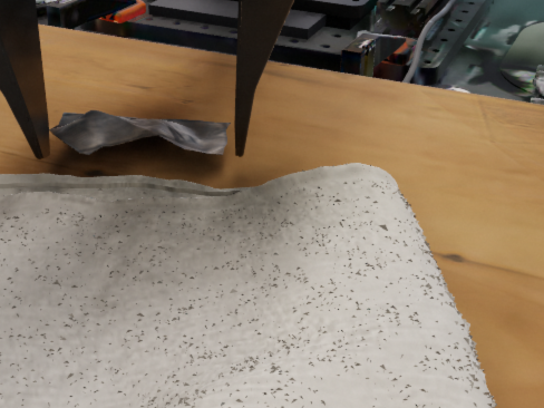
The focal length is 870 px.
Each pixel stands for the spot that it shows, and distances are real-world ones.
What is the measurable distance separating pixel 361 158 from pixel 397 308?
0.132m

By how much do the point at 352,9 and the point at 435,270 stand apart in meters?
0.441

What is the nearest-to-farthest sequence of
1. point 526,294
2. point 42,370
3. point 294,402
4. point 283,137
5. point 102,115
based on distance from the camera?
point 294,402 → point 42,370 → point 526,294 → point 102,115 → point 283,137

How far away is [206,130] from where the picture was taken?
37.9 centimetres

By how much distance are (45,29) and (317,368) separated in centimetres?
34.1

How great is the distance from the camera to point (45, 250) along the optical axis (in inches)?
10.92

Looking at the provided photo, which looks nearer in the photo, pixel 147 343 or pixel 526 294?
pixel 147 343

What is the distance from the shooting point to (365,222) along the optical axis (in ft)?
0.909

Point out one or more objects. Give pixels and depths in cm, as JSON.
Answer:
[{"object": "crumpled foil", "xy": [123, 129], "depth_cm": 34.9}]

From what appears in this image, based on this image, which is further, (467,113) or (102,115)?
(467,113)

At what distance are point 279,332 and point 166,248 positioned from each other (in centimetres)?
5.8

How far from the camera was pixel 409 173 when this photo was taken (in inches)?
13.88

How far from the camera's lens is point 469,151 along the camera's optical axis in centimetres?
37.0

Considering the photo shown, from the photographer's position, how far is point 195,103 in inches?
16.10

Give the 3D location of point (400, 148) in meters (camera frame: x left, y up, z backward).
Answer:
(-0.054, 0.023, -0.371)

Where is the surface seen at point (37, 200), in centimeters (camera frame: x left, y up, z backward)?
(8.1, 0.1, -29.9)

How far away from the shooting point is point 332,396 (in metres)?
0.212

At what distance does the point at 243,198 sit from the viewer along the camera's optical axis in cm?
29.7
